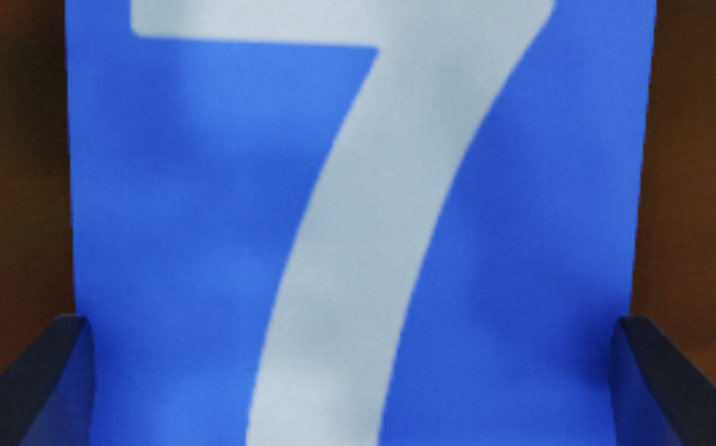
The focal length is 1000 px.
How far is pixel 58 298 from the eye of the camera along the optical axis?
19.0 cm

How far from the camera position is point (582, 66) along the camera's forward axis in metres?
0.134

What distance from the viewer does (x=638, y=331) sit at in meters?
0.132

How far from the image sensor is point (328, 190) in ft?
0.448

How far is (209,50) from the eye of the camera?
5.25 inches

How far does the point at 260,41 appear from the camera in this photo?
133 millimetres

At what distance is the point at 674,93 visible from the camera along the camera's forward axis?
0.184 m

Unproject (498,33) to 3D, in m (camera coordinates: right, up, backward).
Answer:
(0.019, 0.025, -0.133)

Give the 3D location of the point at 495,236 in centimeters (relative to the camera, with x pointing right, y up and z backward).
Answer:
(1.9, -0.2, -13.7)

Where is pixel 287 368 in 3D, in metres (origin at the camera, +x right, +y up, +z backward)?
(-0.010, -0.021, -0.141)

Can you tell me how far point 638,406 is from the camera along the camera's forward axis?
12.6 cm

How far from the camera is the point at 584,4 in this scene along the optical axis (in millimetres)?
132
